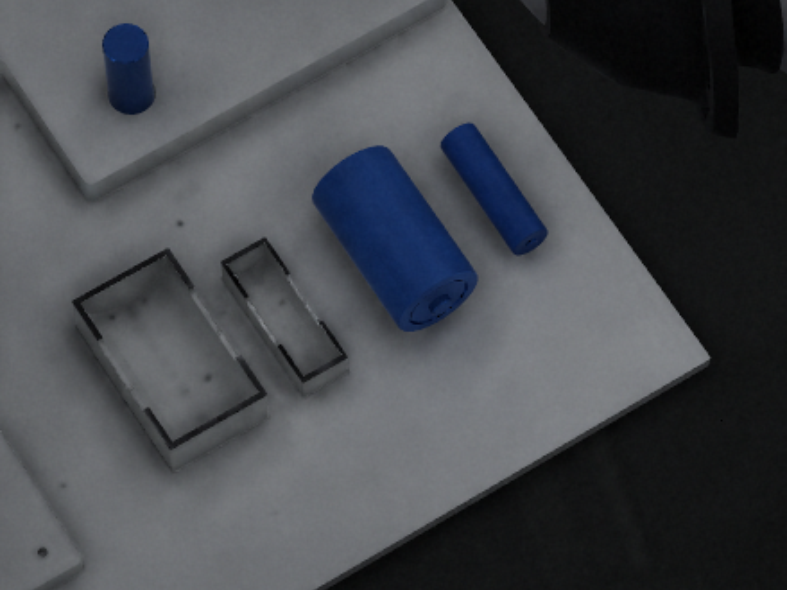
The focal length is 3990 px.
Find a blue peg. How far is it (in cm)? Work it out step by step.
Position in the image: (133, 72)
Edges: (106, 71), (150, 66)
Apparent size = √((150 − 106)² + (71 − 66)²) = 44 px
Actual size ≈ 1.5 cm
Depth = focal length × actual size / apparent size = 3990 × 1.5 / 44 = 136.0 cm
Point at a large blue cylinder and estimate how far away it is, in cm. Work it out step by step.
Position in the image: (389, 203)
Edges: (340, 161), (447, 315)
Apparent size = √((447 − 340)² + (315 − 161)²) = 188 px
Actual size ≈ 6.5 cm
Depth = focal length × actual size / apparent size = 3990 × 6.5 / 188 = 138.0 cm
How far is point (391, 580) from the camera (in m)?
1.366
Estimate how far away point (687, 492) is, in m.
1.384
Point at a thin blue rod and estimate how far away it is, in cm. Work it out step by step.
Position in the image: (465, 138)
Edges: (452, 129), (535, 248)
Apparent size = √((535 − 452)² + (248 − 129)²) = 145 px
Actual size ≈ 5.2 cm
Depth = focal length × actual size / apparent size = 3990 × 5.2 / 145 = 143.1 cm
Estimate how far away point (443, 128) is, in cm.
143.2
